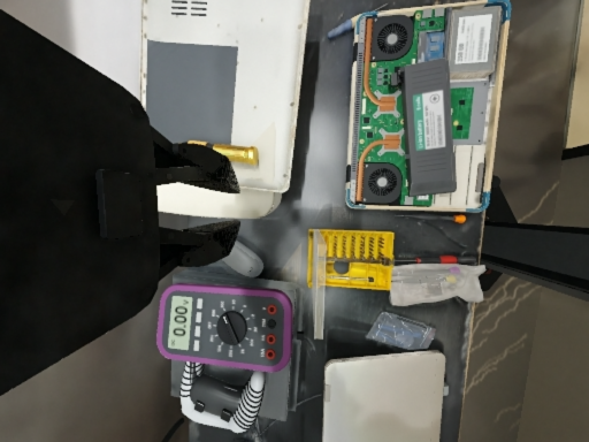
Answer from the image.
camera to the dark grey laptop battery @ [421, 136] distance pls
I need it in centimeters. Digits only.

27.8

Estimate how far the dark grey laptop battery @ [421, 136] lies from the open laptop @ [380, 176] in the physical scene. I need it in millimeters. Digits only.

85

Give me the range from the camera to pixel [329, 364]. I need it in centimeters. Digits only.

29.2

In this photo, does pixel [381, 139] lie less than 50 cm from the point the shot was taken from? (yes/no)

Yes

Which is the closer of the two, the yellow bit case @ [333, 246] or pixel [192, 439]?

yellow bit case @ [333, 246]

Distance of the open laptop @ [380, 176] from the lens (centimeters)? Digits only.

30.4

